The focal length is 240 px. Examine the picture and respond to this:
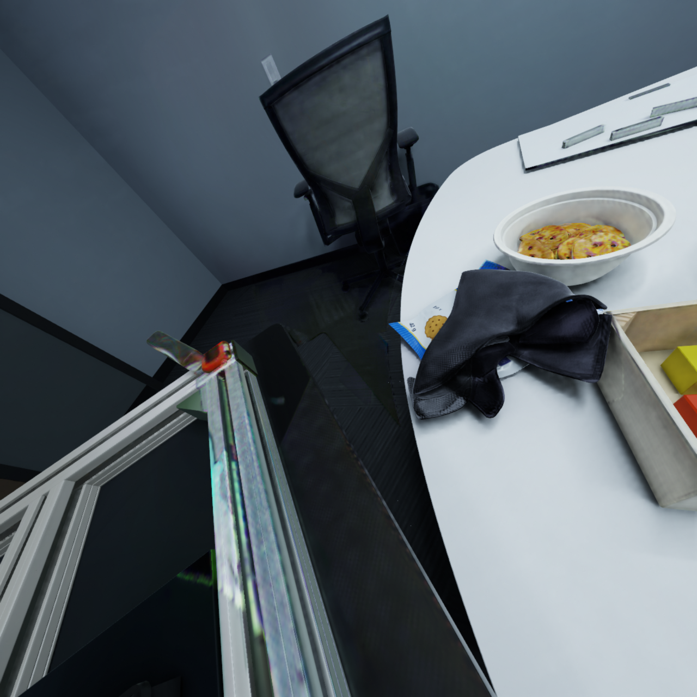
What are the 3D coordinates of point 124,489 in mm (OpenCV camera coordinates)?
(-224, 141, 242)

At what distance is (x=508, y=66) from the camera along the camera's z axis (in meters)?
1.213

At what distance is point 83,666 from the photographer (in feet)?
0.412

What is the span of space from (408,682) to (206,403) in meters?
0.226

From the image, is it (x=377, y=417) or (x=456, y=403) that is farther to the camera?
(x=377, y=417)

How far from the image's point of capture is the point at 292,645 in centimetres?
10.2

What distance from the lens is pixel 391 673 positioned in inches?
4.31

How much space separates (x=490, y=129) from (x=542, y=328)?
1.819 metres

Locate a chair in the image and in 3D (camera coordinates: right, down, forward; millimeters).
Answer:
(331,149), at (-78, -934, 1136)

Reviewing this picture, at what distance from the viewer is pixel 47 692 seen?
0.408 ft

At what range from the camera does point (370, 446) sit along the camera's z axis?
41.94 inches

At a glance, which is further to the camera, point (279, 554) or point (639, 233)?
point (639, 233)

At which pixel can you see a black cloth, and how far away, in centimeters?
(490,305), 28.1 centimeters

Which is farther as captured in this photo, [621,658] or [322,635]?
[621,658]

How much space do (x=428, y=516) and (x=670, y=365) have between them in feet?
2.792

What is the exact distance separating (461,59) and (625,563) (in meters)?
1.957

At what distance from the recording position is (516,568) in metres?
0.176

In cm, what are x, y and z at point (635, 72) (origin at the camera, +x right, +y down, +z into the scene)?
(138.1, -132.9, 116.5)

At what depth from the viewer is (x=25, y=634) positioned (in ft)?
0.562
